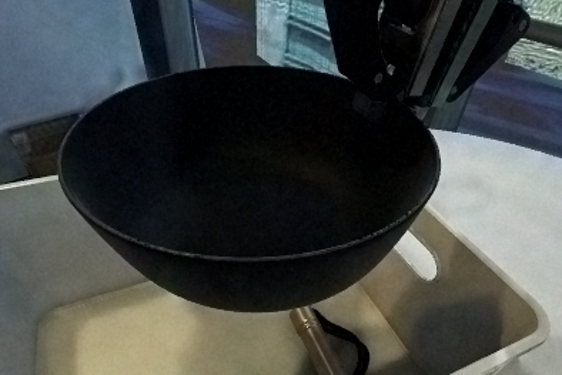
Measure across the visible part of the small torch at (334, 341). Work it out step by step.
True size ~ 5.3 cm
Edge pixels: (309, 355), (352, 333)
Size in the image = sqrt((352 - 309)**2 + (355 - 333)**2) = 48 px
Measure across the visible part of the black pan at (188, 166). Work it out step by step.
True size ~ 16.2 cm
Edge pixels: (61, 188), (435, 188)
Size in the image = 435 - 61 = 374 px
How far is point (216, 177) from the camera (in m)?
0.25
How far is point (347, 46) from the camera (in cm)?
17.3
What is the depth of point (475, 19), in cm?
17.4
